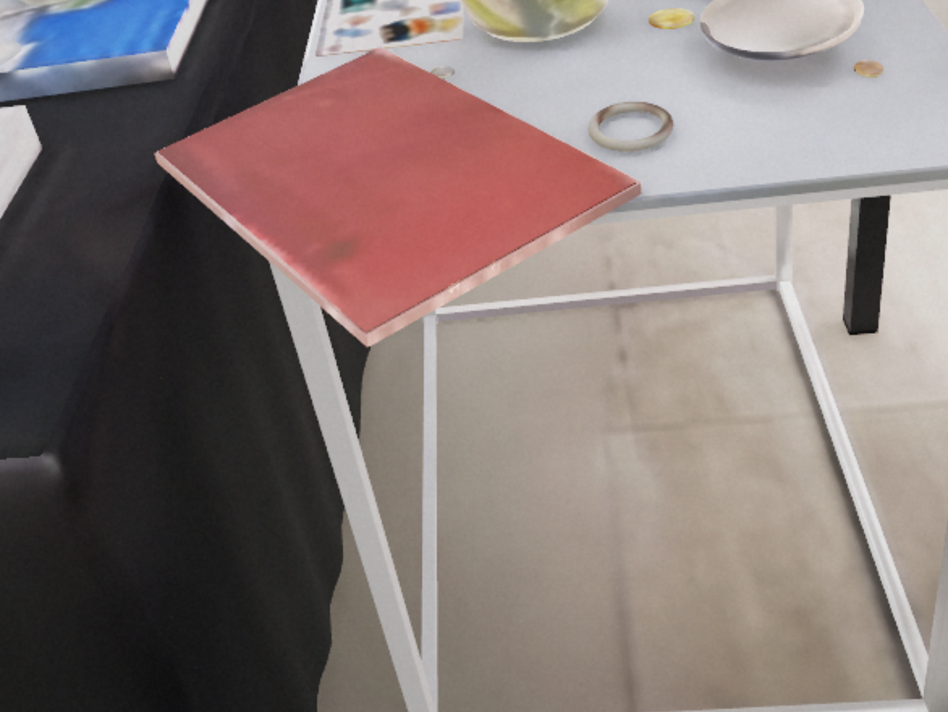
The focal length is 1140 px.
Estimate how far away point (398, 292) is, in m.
0.829
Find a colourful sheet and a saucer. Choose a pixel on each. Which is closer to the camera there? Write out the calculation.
Colourful sheet: at (414, 12), depth ≈ 125.1 cm
Saucer: at (783, 31), depth ≈ 101.7 cm
Compare the depths: 101.7 < 125.1
Answer: saucer
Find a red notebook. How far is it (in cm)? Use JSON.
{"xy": [379, 172], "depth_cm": 96.8}
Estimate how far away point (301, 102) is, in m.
1.094
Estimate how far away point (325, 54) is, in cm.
119.9
